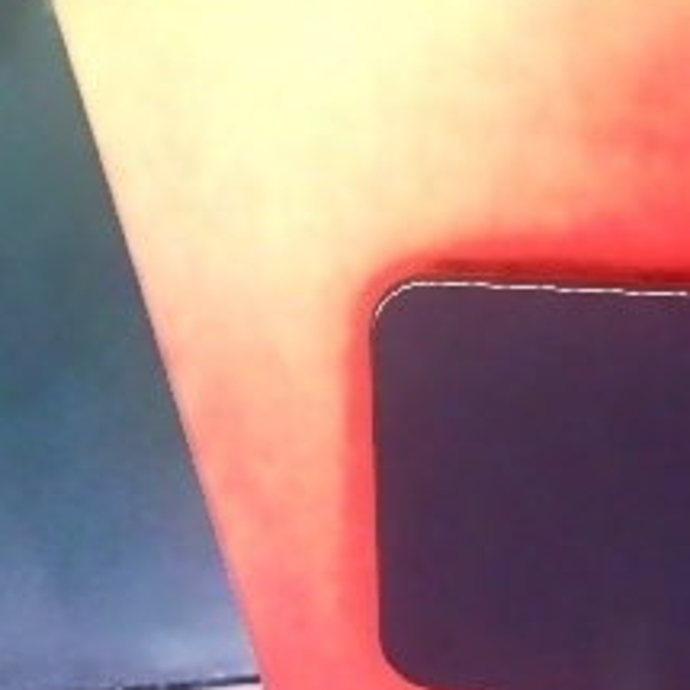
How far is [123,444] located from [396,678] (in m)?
0.093

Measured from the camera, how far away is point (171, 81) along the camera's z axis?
0.751 feet

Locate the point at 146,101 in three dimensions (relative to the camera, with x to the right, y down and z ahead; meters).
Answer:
(-0.031, -0.038, 0.231)

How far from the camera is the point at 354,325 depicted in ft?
0.792

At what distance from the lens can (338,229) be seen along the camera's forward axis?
0.769 feet

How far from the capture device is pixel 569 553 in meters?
0.242

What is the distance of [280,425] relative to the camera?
0.253 m

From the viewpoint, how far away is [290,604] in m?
0.270

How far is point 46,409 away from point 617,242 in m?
0.155

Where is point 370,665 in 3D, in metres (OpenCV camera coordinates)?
(0.005, 0.059, 0.273)

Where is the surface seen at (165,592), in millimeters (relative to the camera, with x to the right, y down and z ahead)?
(-43, 59, 350)

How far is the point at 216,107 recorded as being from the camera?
229 millimetres

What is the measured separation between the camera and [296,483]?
25.8cm

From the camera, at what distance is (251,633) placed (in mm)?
277
